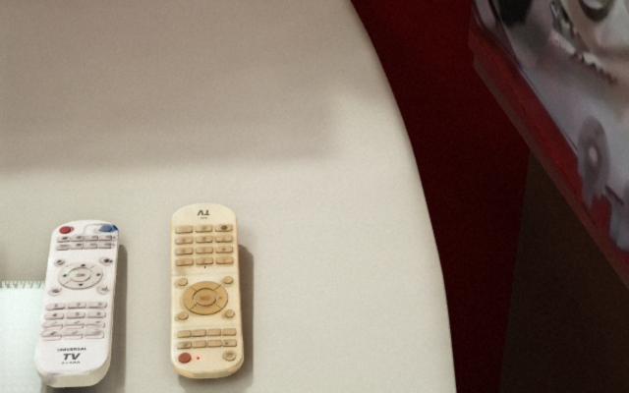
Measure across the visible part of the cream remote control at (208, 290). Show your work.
True size ≈ 4.3 cm
Endpoints: (171, 291), (239, 290)
Size in the image = √((239 - 171)² + (291 - 290)²) = 68 px
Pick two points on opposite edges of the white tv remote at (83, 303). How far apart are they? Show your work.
True size ≈ 4.6 cm
Endpoints: (42, 301), (113, 306)
Size in the image = √((113 - 42)² + (306 - 301)²) = 71 px
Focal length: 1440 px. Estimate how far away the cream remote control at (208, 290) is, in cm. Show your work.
Depth = focal length · true size / size in the image = 1440 · 4.3 / 68 = 91.1 cm
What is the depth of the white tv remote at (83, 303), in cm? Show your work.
Depth = focal length · true size / size in the image = 1440 · 4.6 / 71 = 93.3 cm
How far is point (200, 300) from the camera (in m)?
0.904
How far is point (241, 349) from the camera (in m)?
0.878
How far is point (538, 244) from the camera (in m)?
1.509
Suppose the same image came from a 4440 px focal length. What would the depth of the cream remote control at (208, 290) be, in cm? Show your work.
Depth = focal length · true size / size in the image = 4440 · 4.3 / 68 = 280.8 cm
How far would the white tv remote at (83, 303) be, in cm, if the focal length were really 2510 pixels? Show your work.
Depth = focal length · true size / size in the image = 2510 · 4.6 / 71 = 162.6 cm
